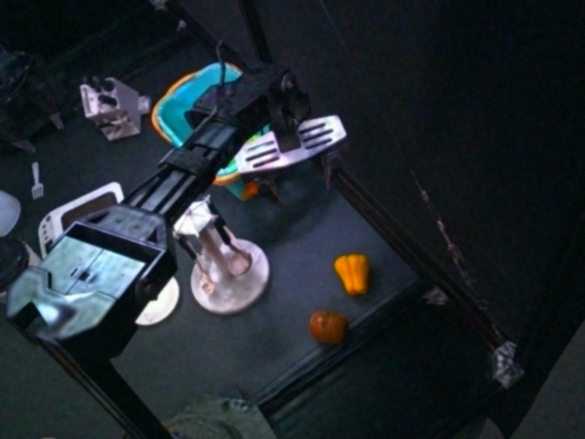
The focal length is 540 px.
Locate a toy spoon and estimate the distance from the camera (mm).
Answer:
(204, 282), 887 mm

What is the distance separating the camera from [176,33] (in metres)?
1.291

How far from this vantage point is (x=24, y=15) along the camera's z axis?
1.264m

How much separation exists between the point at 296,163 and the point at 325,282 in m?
0.247

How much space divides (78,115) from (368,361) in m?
0.866

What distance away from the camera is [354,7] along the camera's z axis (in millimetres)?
577

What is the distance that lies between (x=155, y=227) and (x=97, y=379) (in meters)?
0.132

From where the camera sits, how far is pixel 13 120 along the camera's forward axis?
3.887ft

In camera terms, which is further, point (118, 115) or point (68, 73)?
point (68, 73)

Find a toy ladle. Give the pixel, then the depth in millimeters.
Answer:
(238, 266), 892 millimeters

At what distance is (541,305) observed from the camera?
0.559 metres

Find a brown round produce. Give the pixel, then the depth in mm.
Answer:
(330,324), 801 mm

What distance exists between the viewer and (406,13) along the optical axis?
49.8cm

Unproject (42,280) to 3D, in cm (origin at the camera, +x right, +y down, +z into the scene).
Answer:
(-19.5, 4.7, 42.3)

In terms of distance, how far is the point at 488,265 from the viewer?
66.9 centimetres

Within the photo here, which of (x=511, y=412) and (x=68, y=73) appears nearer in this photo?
(x=511, y=412)

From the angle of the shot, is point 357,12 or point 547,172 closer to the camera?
point 547,172

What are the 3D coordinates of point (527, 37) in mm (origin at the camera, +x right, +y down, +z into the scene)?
(166, -129, 383)

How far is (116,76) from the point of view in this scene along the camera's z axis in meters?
1.273

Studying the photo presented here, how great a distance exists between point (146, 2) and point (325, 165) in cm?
87.9
